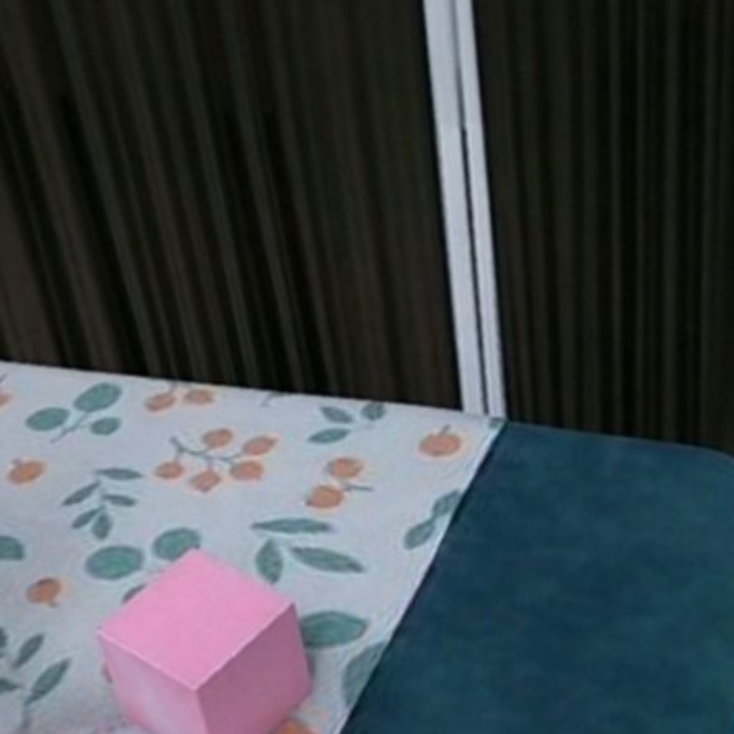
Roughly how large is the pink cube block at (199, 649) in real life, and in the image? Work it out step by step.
Real size ≈ 9.2 cm
Edges: (141, 590), (275, 727)
Size in the image = √((275 - 141)² + (727 - 590)²) = 192 px
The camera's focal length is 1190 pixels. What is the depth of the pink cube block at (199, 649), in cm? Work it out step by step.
Distance from the camera = focal length × real size / size in the image = 1190 × 9.2 / 192 = 57.0 cm
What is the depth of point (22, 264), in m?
1.382
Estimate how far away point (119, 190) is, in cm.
131.8
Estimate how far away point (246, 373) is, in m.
1.437
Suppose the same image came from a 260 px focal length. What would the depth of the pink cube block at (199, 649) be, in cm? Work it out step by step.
Distance from the camera = focal length × real size / size in the image = 260 × 9.2 / 192 = 12.5 cm
